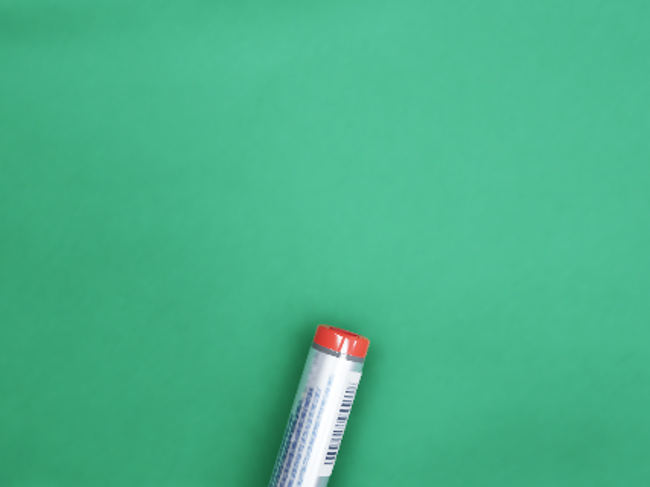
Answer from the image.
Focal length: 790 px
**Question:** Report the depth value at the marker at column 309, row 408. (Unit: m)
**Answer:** 0.236 metres

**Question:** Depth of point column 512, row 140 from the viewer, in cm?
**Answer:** 25.0 centimetres

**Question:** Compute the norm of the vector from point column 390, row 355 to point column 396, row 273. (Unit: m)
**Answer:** 0.026 metres

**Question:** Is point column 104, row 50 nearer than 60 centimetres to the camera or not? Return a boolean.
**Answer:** True

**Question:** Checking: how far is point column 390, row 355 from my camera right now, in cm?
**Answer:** 25.1 centimetres

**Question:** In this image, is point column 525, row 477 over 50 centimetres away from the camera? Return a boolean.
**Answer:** False

